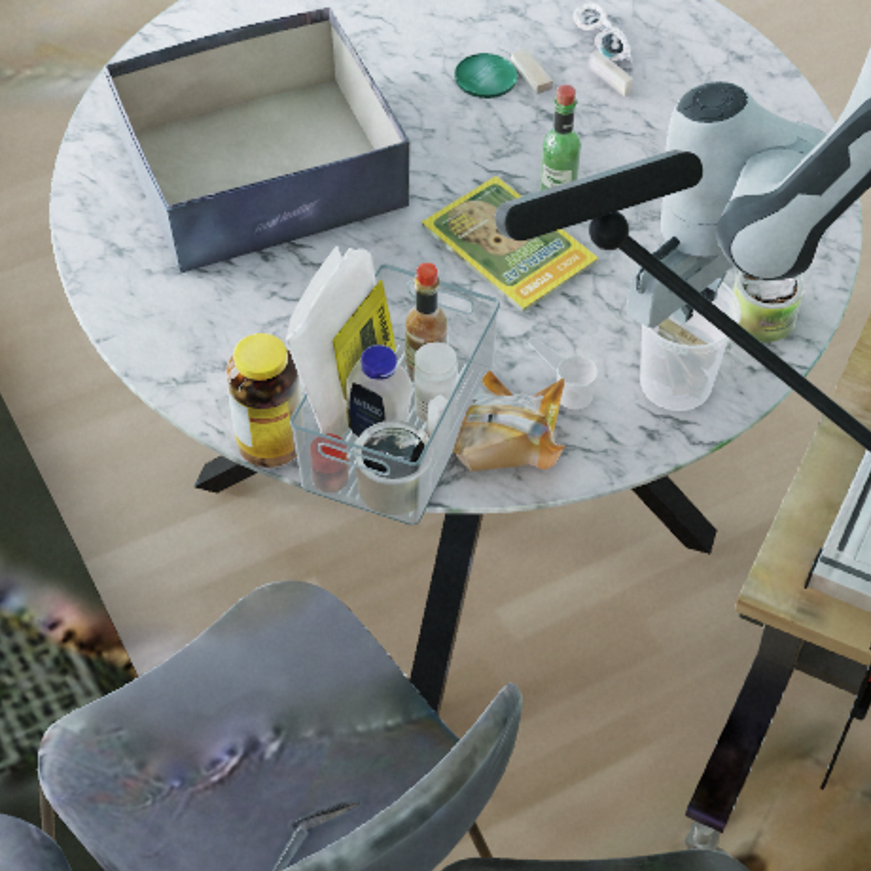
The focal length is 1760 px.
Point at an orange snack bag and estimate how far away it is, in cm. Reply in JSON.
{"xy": [514, 419], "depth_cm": 195.4}
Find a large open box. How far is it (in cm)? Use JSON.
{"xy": [207, 152], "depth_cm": 226.9}
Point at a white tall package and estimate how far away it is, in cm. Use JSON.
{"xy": [303, 336], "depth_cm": 184.1}
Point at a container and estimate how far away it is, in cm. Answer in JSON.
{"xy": [417, 483], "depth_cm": 188.8}
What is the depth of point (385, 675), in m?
2.128
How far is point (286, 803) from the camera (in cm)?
206.5
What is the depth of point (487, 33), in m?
2.453
